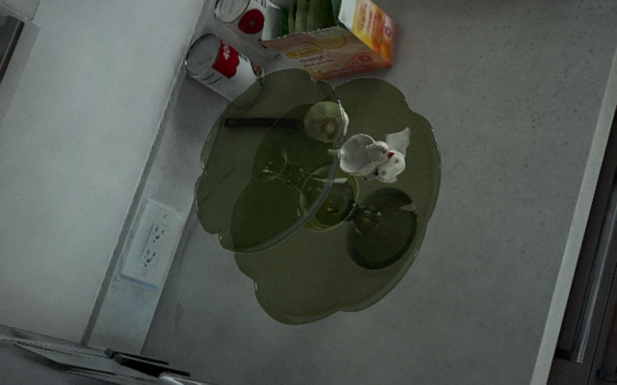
[INFO] distance camera to the china hen @ (364, 163) (mm): 938
[INFO] the green glass cake stand @ (254, 188) camera depth (mm): 886
[INFO] the surface at (82, 106) depth value (mm): 1152
